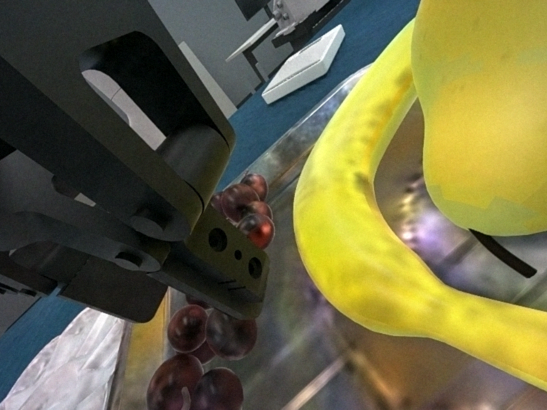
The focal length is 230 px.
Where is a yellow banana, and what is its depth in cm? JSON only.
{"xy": [384, 290], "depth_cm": 5.9}
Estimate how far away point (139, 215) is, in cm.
3.2
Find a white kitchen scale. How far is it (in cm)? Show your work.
Position in the image: (290, 76)
Edges: (262, 95), (341, 43)
Apparent span = sqrt((341 - 262)^2 + (95 - 43)^2) = 95 px
Physical span ≈ 13.0 cm
Depth = focal length * physical span / apparent span = 230 * 13.0 / 95 = 31.5 cm
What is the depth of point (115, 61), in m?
0.036
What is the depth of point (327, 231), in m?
0.078
